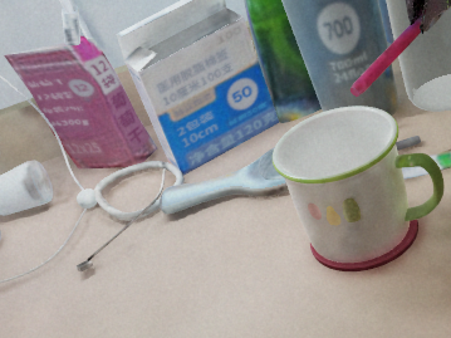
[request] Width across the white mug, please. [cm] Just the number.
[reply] 9.7
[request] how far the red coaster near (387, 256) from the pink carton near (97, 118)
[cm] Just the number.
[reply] 36.9
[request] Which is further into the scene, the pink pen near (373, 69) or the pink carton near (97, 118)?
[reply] pink carton
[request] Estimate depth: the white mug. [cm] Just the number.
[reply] 72.2
